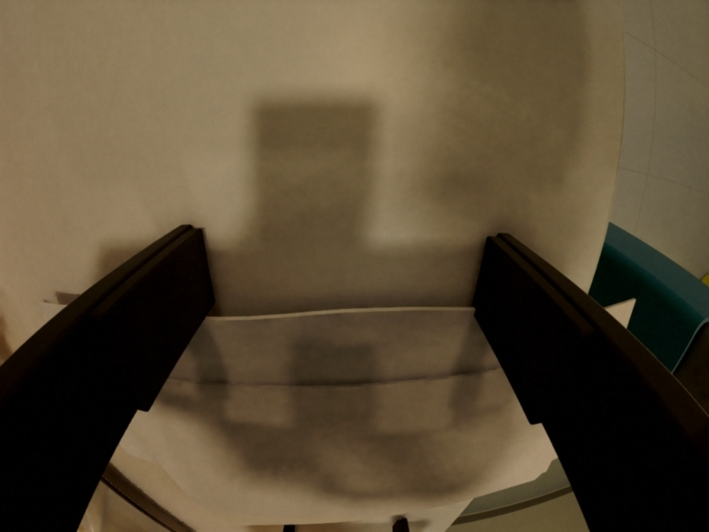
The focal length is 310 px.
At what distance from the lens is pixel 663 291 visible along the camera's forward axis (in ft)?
0.739

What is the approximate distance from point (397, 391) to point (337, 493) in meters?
0.073

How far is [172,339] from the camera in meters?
0.056

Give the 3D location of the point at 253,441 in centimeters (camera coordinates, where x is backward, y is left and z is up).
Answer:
(-10.0, 3.8, -6.7)

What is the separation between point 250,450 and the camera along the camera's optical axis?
10.2 centimetres

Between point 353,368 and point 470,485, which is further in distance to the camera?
point 470,485

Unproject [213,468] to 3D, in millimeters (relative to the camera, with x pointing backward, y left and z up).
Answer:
(-109, 64, -92)

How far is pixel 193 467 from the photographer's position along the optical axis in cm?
10.9

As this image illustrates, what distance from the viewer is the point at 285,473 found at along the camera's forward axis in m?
0.109

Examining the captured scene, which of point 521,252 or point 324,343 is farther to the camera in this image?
point 324,343

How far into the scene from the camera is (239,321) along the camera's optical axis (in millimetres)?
75

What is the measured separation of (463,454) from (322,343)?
0.268 ft

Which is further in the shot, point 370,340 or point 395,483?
point 395,483

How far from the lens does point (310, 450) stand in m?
0.101

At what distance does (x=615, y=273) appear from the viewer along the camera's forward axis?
0.310m

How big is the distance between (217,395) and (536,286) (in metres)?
0.099

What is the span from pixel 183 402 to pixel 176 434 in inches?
0.94
